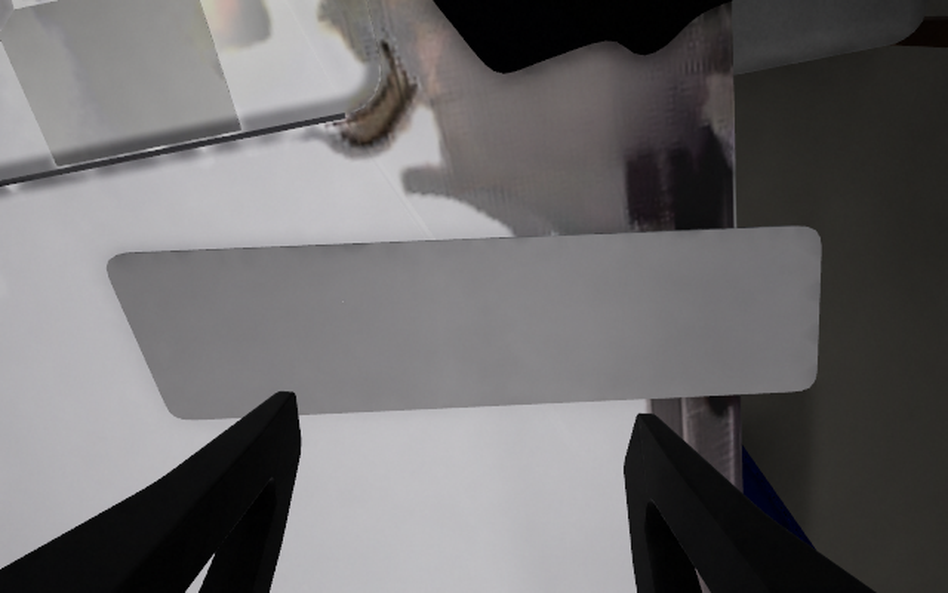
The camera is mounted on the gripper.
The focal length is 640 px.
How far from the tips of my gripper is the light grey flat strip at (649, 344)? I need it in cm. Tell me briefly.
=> My estimate: 17.3 cm.
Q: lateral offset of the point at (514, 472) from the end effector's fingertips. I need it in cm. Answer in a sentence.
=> My estimate is 1.8 cm to the right.
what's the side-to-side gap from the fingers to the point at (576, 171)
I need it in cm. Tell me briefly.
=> About 3.8 cm to the right, I think.
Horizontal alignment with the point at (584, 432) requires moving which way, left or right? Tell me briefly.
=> Right for the point at (584, 432).
